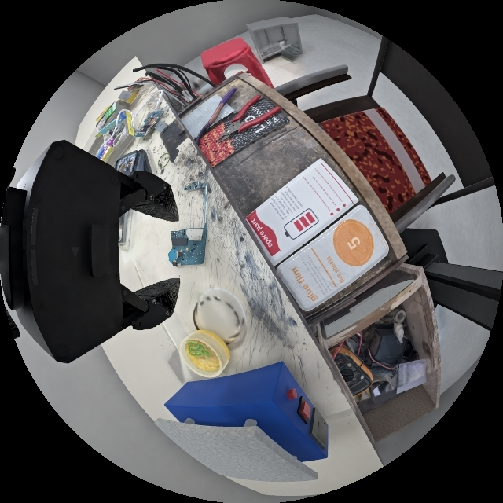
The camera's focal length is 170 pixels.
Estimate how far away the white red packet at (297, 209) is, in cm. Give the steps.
Actual size: about 8.9 cm
Endpoints: (281, 188), (317, 234)
Apparent size = sqrt((317 - 281)^2 + (234 - 188)^2) = 58 px
Distance = focal length * actual size / apparent size = 170 * 8.9 / 58 = 26.1 cm
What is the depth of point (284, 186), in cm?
25.9
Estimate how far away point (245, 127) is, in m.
0.270
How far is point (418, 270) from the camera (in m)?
0.192
